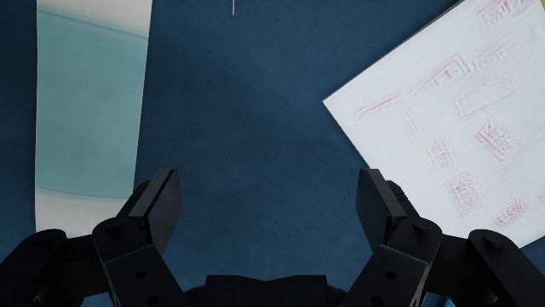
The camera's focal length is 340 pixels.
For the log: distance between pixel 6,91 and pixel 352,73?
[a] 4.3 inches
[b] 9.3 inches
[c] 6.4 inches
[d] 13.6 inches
[b] 9.3 inches
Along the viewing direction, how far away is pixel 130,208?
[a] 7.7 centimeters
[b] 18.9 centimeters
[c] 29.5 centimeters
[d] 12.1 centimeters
[d] 12.1 centimeters
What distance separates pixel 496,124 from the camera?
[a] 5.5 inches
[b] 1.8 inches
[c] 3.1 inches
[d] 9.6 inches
[d] 9.6 inches
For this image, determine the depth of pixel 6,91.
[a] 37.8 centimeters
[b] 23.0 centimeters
[b] 23.0 centimeters
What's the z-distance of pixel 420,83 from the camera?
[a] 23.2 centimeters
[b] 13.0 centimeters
[a] 23.2 centimeters
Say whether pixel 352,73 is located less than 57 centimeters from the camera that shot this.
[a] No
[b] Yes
[b] Yes
